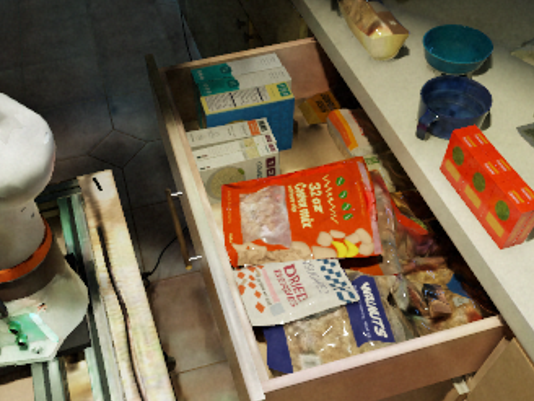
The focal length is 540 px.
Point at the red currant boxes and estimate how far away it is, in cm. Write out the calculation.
Position in the image: (476, 168)
Edge pixels: (449, 143), (528, 233)
Size in the image = sqrt((528 - 449)^2 + (233 - 143)^2) = 120 px
Actual size ≈ 16.6 cm
Distance from the camera = focal length * actual size / size in the image = 540 * 16.6 / 120 = 74.7 cm
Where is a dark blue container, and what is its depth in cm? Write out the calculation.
Position in the image: (435, 106)
Edge pixels: (418, 107), (490, 107)
Size in the image = 490 - 418 = 72 px
Actual size ≈ 11.2 cm
Distance from the camera = focal length * actual size / size in the image = 540 * 11.2 / 72 = 84.0 cm
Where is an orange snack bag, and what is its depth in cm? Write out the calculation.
Position in the image: (341, 198)
Edge pixels: (223, 225), (375, 204)
Size in the image = sqrt((375 - 223)^2 + (225 - 204)^2) = 153 px
Actual size ≈ 26.2 cm
Distance from the camera = focal length * actual size / size in the image = 540 * 26.2 / 153 = 92.5 cm
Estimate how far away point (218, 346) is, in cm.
169.2
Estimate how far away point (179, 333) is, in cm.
172.4
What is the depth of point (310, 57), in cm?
118.8
